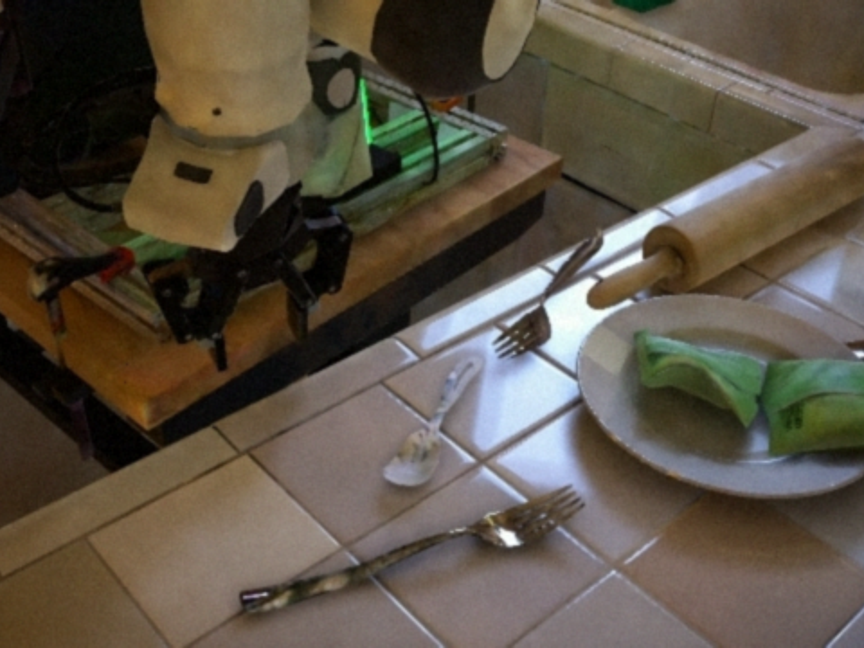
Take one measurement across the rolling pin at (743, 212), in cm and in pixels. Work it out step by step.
Actual size: about 5.7 cm
Edge pixels: (731, 189), (762, 250)
Size in the image = sqrt((762 - 731)^2 + (250 - 189)^2) = 68 px
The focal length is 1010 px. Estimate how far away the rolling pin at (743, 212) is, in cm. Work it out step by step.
Depth = focal length * actual size / size in the image = 1010 * 5.7 / 68 = 84.7 cm
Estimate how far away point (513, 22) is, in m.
0.539
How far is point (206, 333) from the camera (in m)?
0.691
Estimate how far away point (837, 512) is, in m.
0.637
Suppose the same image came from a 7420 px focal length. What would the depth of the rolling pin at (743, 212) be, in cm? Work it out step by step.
Depth = focal length * actual size / size in the image = 7420 * 5.7 / 68 = 622.0 cm
